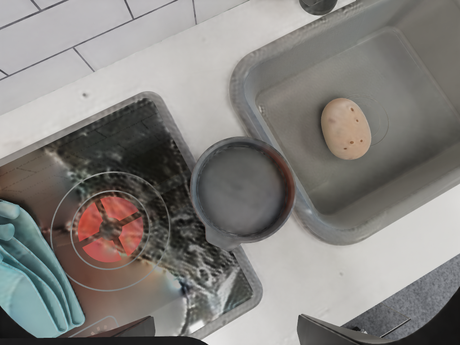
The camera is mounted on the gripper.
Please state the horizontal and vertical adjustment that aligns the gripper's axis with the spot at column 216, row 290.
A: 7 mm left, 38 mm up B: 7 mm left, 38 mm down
B
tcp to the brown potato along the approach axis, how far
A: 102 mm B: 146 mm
B
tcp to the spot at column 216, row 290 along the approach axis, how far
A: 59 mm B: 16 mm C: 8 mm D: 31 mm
A
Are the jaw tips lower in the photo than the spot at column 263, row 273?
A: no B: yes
B
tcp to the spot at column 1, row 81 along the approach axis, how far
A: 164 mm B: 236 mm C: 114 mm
C
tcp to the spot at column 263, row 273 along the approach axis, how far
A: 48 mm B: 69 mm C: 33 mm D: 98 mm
B
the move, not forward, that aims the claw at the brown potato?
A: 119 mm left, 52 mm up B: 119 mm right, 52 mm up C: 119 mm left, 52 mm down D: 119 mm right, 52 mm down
B
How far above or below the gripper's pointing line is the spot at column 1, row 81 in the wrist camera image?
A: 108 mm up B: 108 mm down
A
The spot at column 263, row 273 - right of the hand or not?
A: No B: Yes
B
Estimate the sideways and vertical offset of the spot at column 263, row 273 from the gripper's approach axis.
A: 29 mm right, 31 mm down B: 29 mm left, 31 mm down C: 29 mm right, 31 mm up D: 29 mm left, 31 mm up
A
